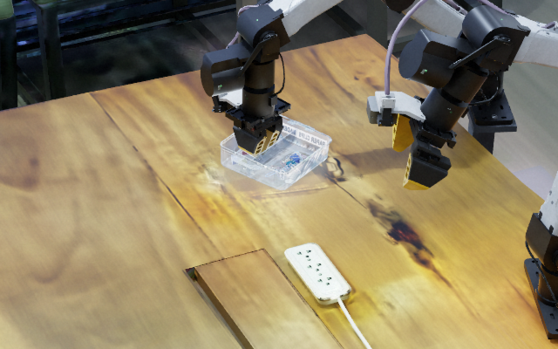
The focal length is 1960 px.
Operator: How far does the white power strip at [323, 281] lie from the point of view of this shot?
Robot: The camera is 3.15 m from the white power strip at [323, 281].
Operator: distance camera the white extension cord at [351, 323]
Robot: Approximately 3.08 m.
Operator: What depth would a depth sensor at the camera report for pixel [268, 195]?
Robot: 3.39 m.
